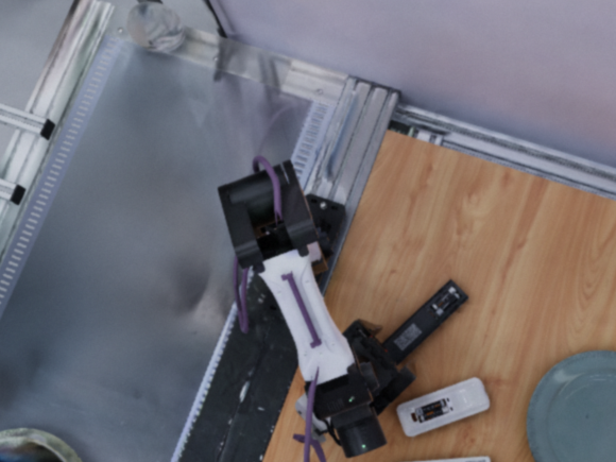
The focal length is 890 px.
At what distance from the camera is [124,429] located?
4.538 ft

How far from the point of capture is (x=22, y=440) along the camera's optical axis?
4.385 feet

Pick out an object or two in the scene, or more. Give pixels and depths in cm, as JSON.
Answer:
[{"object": "black remote control", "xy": [430, 320], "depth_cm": 134.8}, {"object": "white remote control", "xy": [455, 396], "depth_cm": 131.2}, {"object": "round plate", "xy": [592, 427], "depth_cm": 129.3}]

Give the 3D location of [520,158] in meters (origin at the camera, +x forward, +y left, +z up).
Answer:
(1.443, -0.346, 0.117)

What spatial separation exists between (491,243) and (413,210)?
130mm

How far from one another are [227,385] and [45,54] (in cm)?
140.1

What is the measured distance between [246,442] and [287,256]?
491 millimetres

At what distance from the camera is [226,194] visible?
1.01 metres

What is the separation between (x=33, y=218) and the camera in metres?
1.48

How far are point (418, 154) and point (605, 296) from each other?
357mm

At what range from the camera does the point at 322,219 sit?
4.522 ft

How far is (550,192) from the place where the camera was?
1382 millimetres

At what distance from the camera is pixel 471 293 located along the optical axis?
53.71 inches

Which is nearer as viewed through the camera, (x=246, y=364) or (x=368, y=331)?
(x=368, y=331)

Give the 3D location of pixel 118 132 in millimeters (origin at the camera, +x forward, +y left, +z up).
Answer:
(1497, 322, 168)

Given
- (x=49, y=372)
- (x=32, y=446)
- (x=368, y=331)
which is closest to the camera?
(x=368, y=331)

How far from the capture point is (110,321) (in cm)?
142.5

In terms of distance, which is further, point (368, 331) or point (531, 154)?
point (531, 154)
